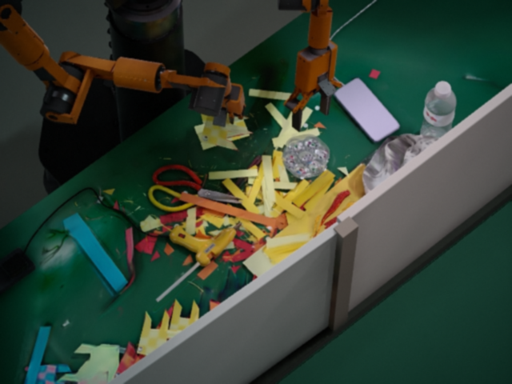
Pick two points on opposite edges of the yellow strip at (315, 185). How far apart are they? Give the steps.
Physical size: about 10.8 cm
Opposite edges: (295, 204), (331, 172)
Size in the image = sqrt((331 - 295)^2 + (204 - 172)^2) = 48 px
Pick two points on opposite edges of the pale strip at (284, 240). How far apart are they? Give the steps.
Physical size: about 9.3 cm
Opposite edges: (267, 244), (310, 236)
Size in the image = sqrt((310 - 267)^2 + (244 - 236)^2) = 44 px
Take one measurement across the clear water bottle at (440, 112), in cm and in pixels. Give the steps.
Physical size: about 6.4 cm
Opposite edges: (424, 110), (454, 115)
Size in the image = sqrt((454 - 424)^2 + (115 - 110)^2) = 30 px
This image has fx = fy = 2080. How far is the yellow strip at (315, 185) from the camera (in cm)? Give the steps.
Depth = focal length * physical size / size in the image = 2080 * 10.8 / 48 = 468.0 cm
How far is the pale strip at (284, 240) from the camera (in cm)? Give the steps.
Depth = focal length * physical size / size in the image = 2080 * 9.3 / 44 = 439.6 cm
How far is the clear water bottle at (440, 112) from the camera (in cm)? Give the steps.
Depth = focal length * physical size / size in the image = 2080 * 6.4 / 30 = 443.7 cm
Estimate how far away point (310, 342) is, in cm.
427.3
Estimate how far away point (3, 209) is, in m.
5.268
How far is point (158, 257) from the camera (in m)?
4.389
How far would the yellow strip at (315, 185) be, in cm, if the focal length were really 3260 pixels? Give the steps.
Depth = focal length * physical size / size in the image = 3260 * 10.8 / 48 = 733.5 cm
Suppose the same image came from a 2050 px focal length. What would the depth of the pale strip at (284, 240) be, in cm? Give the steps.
Depth = focal length * physical size / size in the image = 2050 * 9.3 / 44 = 433.3 cm
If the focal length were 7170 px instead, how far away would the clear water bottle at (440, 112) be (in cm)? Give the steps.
Depth = focal length * physical size / size in the image = 7170 * 6.4 / 30 = 1529.6 cm
